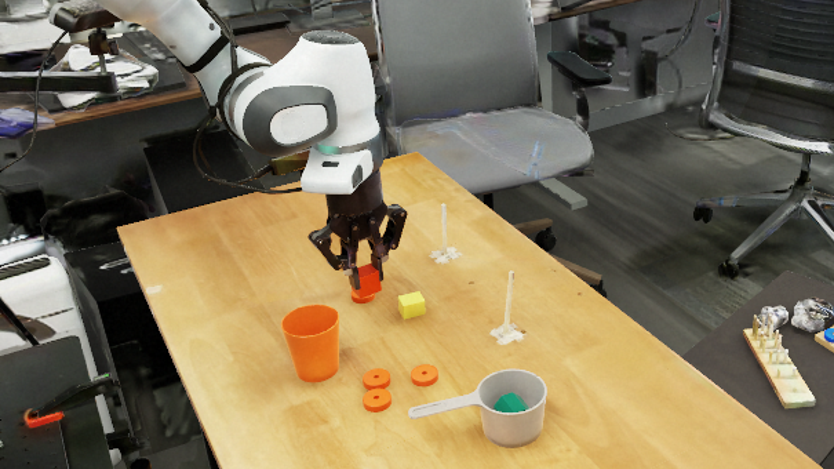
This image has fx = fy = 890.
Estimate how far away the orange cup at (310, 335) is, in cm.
120.2
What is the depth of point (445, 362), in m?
1.243
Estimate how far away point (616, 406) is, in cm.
115.2
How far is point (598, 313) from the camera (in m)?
1.340
